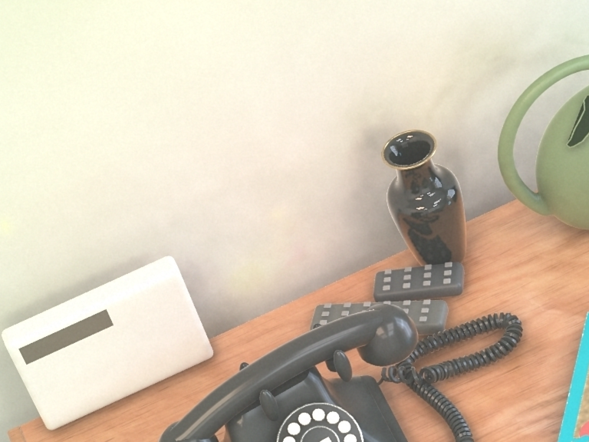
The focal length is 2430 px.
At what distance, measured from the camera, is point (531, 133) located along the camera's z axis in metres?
2.447

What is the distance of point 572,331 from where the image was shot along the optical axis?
2270 mm

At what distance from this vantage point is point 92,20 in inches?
86.32

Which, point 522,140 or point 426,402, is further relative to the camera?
point 522,140

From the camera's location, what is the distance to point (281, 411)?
215.0 cm

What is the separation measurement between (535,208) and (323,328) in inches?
11.69

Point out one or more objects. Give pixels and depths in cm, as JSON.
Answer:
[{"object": "dark gray remote control", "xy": [398, 285], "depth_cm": 235.2}, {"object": "black vase", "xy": [435, 219], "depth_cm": 231.2}, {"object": "black telephone", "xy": [373, 332], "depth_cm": 216.1}]

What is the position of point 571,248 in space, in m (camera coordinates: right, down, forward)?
(0.268, 0.026, 2.351)

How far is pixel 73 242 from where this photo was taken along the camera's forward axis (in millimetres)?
2333

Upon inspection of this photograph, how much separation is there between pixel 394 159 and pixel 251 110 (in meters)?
0.144

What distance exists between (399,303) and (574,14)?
33.2cm

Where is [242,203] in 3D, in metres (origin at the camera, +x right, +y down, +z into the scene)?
(-0.051, -0.017, 2.375)

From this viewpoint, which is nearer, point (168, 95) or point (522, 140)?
point (168, 95)

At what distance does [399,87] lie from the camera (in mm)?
2355

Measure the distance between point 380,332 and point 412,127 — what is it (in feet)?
0.988

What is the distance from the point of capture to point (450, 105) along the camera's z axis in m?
2.390

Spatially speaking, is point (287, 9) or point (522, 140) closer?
point (287, 9)

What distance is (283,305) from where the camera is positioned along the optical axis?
2.400m
